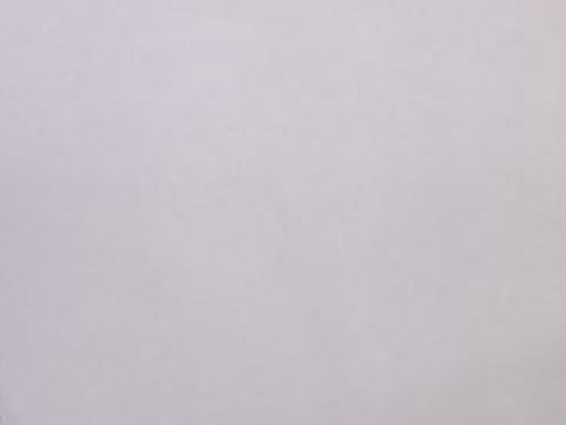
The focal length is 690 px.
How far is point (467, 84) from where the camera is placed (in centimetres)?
5.4

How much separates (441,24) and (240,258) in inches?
1.06

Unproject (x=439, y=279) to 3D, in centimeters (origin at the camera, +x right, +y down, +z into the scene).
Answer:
(1.4, 0.6, 6.1)

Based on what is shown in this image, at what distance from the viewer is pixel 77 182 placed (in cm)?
6.2

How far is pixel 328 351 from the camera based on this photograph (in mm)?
65

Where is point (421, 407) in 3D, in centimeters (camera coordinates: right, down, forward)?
(1.3, 1.9, 6.6)

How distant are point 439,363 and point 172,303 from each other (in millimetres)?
26

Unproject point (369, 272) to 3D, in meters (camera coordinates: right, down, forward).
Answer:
(0.008, 0.005, 0.061)

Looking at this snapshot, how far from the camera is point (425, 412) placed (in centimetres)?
6.7

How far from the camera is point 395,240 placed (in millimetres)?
60

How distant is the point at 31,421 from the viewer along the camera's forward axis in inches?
2.88

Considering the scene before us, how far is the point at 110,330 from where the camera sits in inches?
2.65

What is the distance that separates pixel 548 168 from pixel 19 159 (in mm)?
45

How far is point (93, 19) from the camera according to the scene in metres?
0.06

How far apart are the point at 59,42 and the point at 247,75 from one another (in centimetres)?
1.5

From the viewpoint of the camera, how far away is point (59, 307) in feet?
0.22
